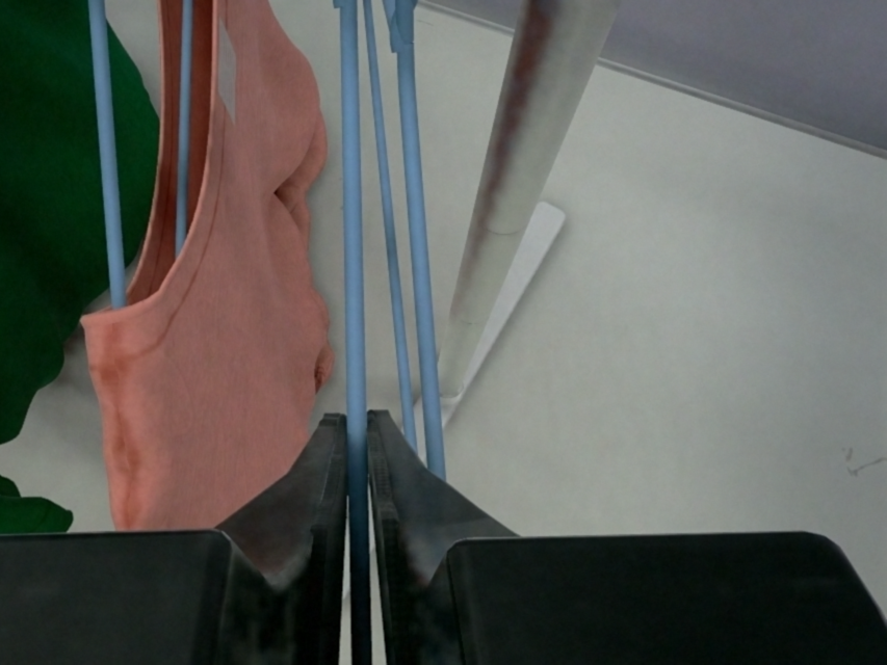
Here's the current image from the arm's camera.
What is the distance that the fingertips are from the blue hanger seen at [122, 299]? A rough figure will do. 8 cm
